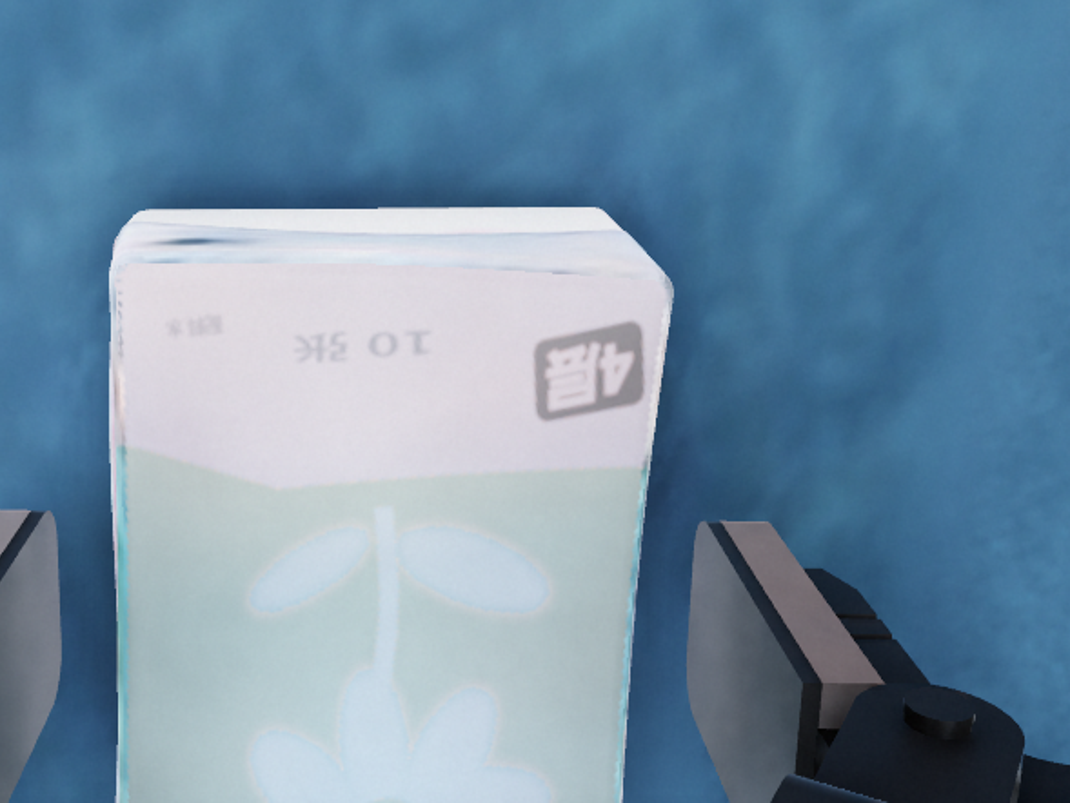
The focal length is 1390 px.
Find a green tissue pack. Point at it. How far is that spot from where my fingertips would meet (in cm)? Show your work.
Where the fingertips would meet: pixel (374, 597), depth: about 15.0 cm
Green tissue pack: pixel (315, 449), depth: about 13.3 cm
Forward = object depth - fingertip depth = 13.3 - 15.0 = -1.7 cm
Right of the fingertips: about -0.6 cm
Down from the fingertips: about -1.8 cm
Total distance = sqrt(forward^2 + right^2 + down^2) = sqrt((-1.7)^2 + (-0.6)^2 + (-1.8)^2) = 2.5 cm
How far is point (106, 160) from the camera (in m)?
0.166
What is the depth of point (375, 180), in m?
0.166
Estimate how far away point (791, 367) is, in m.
0.171
